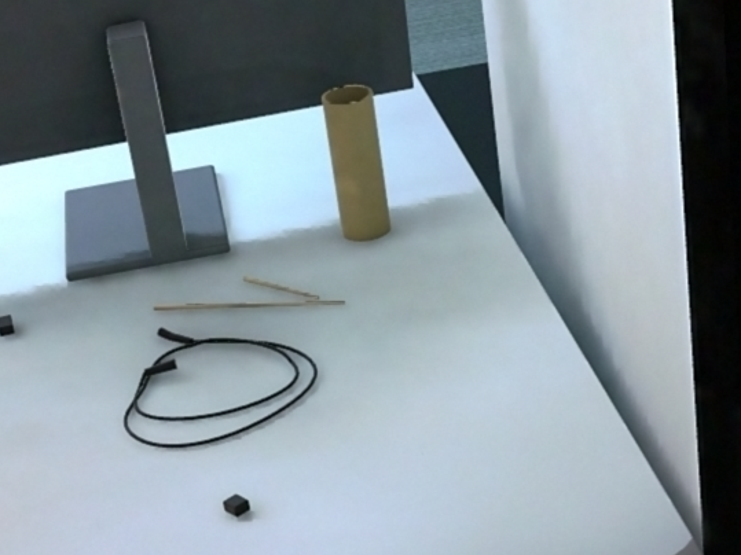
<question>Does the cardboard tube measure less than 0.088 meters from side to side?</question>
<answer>yes</answer>
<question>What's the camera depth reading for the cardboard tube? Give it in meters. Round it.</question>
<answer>about 1.7 meters</answer>
